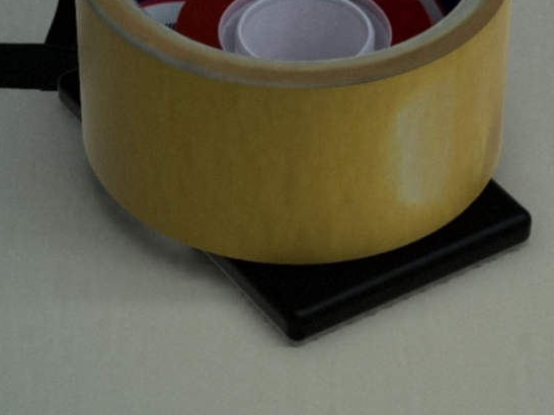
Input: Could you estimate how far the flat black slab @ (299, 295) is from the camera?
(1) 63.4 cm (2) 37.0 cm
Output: (1)
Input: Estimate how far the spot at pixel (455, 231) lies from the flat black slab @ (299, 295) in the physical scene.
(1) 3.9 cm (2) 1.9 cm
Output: (1)
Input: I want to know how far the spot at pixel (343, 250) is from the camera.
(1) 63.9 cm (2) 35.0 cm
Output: (1)
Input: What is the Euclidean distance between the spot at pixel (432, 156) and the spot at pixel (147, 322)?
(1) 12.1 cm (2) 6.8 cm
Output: (2)
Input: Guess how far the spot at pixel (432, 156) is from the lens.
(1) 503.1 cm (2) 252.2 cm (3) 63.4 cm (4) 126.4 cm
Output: (3)
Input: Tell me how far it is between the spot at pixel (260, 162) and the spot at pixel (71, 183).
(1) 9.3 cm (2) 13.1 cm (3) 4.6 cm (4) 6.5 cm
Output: (4)
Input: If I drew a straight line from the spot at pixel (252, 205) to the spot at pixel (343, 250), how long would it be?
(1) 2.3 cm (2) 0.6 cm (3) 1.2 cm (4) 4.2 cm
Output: (1)
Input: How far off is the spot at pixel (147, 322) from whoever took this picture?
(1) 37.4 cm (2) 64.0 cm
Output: (2)
